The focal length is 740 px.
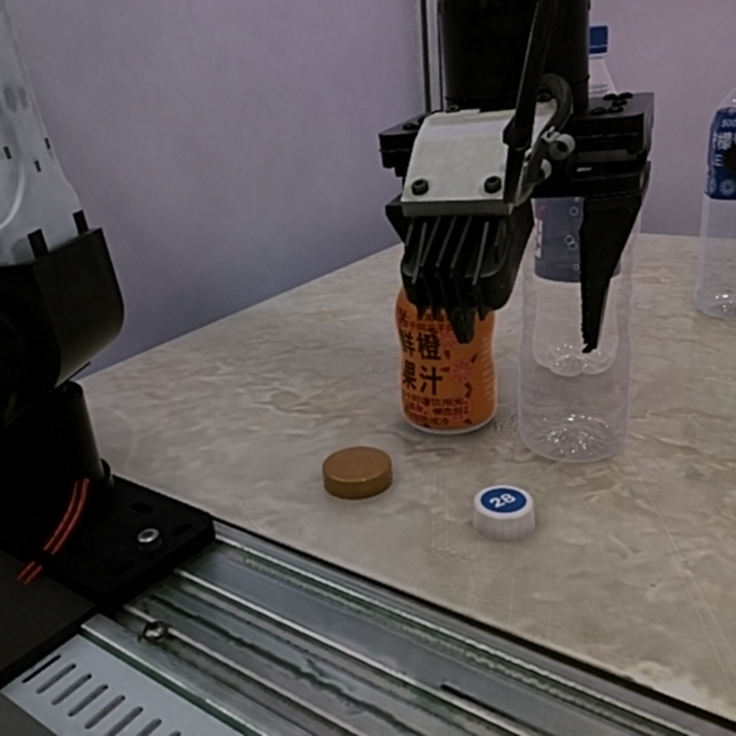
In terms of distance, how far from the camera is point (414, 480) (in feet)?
1.388

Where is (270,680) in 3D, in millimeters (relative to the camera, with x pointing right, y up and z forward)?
(-38, -123, 295)

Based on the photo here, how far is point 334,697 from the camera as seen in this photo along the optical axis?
284mm

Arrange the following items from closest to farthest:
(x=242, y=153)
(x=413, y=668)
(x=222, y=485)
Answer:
(x=413, y=668)
(x=222, y=485)
(x=242, y=153)

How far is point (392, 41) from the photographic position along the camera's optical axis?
0.963 meters

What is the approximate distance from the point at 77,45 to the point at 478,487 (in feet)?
1.615

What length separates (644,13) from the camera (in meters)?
0.860

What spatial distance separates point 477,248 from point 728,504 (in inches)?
9.14

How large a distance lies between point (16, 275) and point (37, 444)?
0.091 meters

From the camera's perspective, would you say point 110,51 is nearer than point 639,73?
Yes

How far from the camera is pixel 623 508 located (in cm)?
38.1

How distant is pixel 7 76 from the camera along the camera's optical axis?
0.321 m

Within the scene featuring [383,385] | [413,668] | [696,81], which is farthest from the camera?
[696,81]

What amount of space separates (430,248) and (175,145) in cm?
55.3

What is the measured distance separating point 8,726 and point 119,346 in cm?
45.3

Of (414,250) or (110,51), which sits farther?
(110,51)

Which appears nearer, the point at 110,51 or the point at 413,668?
the point at 413,668

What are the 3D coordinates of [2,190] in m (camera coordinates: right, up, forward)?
(-0.156, 0.076, 0.318)

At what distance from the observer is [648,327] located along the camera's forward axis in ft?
2.018

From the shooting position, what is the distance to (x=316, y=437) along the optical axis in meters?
0.481

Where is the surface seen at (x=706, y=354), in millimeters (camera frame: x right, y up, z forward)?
(251, 10, 553)

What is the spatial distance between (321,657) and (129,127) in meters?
0.525

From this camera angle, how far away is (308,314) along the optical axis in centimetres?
71.9
